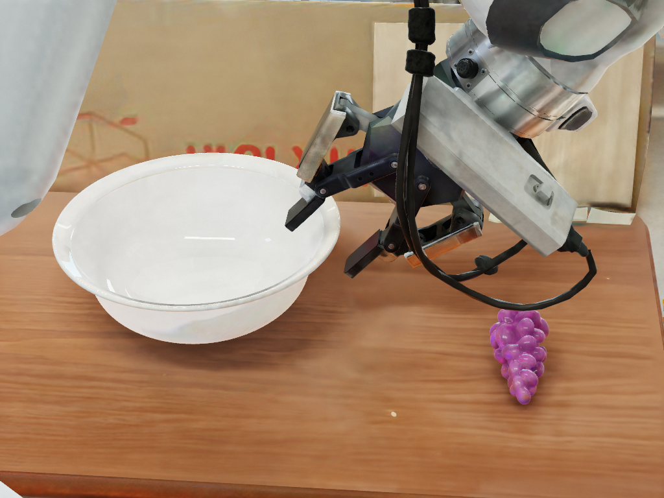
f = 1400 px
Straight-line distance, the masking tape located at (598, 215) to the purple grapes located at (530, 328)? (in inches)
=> Approx. 8.3 in.
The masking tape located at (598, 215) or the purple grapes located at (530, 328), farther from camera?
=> The masking tape.
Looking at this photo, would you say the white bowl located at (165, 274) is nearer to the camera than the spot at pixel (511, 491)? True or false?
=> False.
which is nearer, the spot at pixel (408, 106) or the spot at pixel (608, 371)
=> The spot at pixel (408, 106).
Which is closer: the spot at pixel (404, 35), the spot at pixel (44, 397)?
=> The spot at pixel (44, 397).
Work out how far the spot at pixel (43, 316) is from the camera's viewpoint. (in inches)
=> Approx. 41.1 in.
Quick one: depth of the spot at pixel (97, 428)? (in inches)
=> Approx. 37.0 in.
